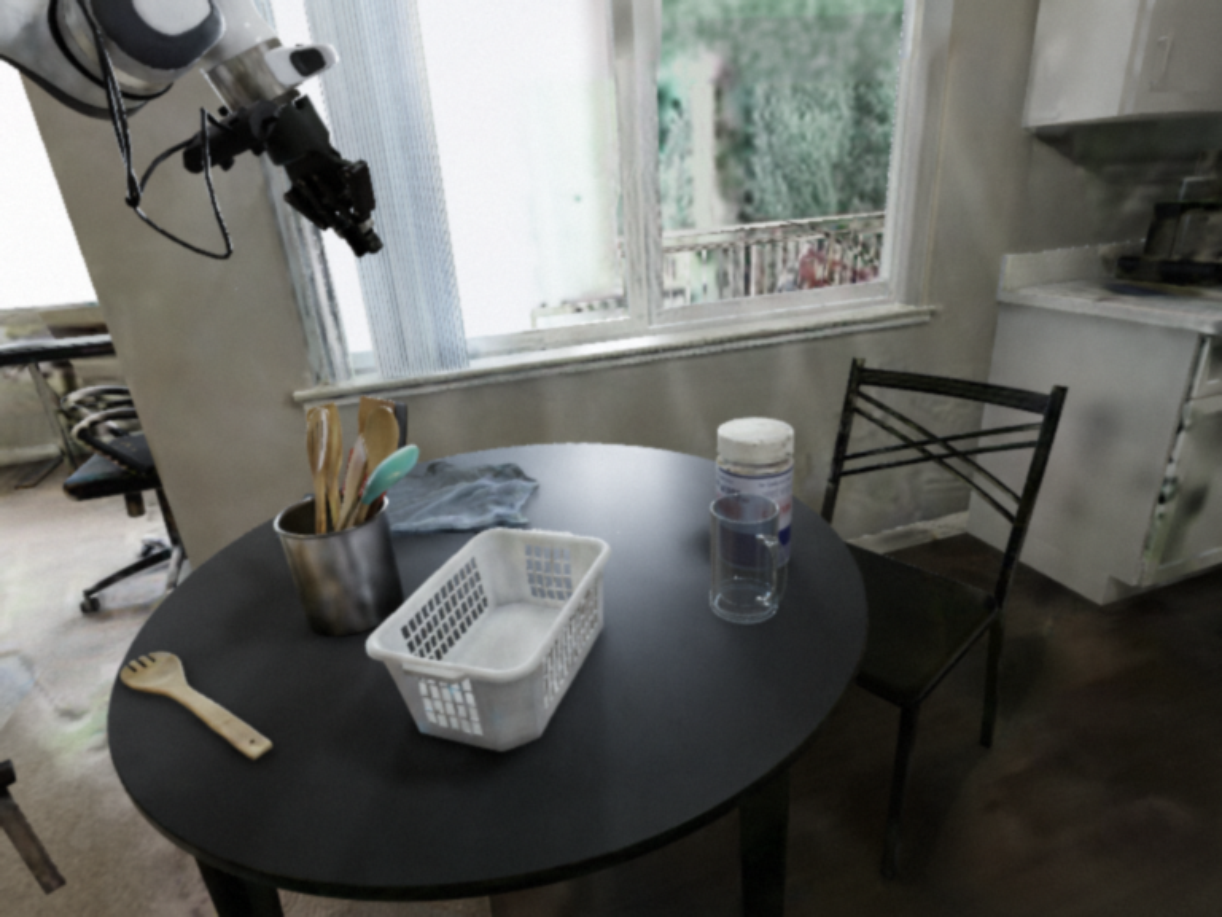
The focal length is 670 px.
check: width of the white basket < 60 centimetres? yes
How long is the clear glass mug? around 17.1 centimetres
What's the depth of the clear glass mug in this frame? around 85.3 centimetres
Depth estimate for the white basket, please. around 87.6 centimetres
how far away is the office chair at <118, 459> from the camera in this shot around 209.5 centimetres
